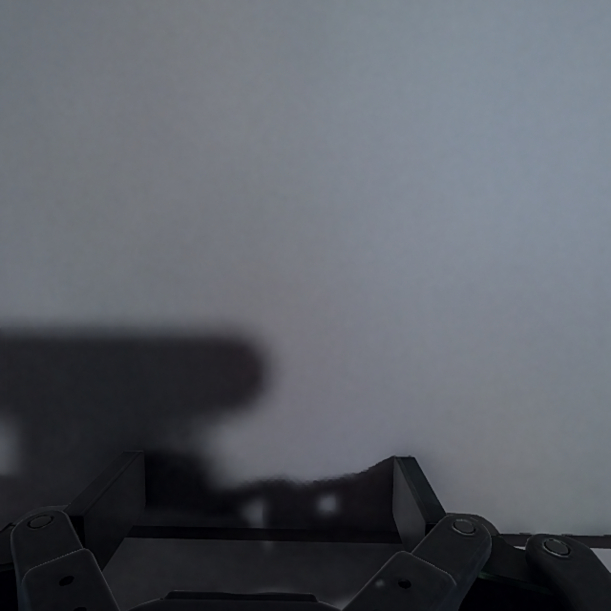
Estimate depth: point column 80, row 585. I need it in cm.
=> 7.4
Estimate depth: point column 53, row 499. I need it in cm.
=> 14.6
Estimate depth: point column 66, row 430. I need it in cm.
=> 14.3
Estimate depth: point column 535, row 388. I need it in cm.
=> 14.0
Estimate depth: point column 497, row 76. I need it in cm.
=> 12.8
